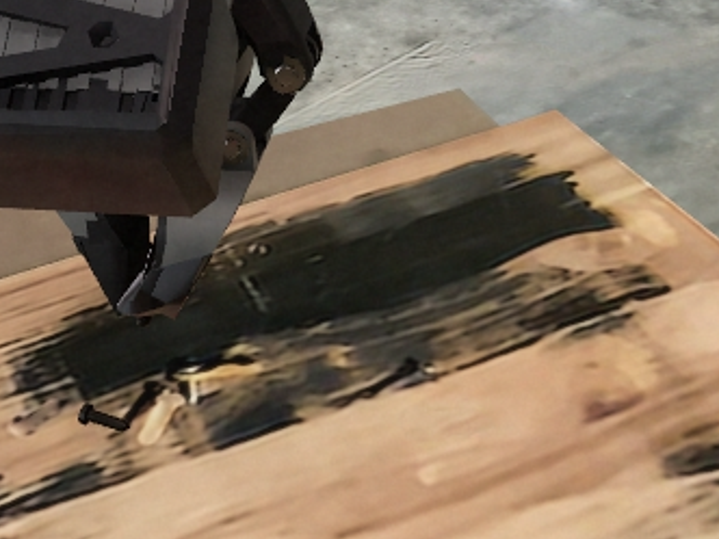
| the surface at (217, 122) vs the surface at (226, 507) nearer | the surface at (217, 122) |
| depth of the surface at (59, 137) | 146 mm |
| 3D dist the surface at (226, 507) to the surface at (323, 492) | 26 mm |
| sensor-to-surface at (323, 492) distance | 290 mm |
| depth of the surface at (137, 442) | 305 mm |
| distance from camera to the surface at (189, 386) | 322 mm |
| the surface at (663, 224) distance to camera | 374 mm |
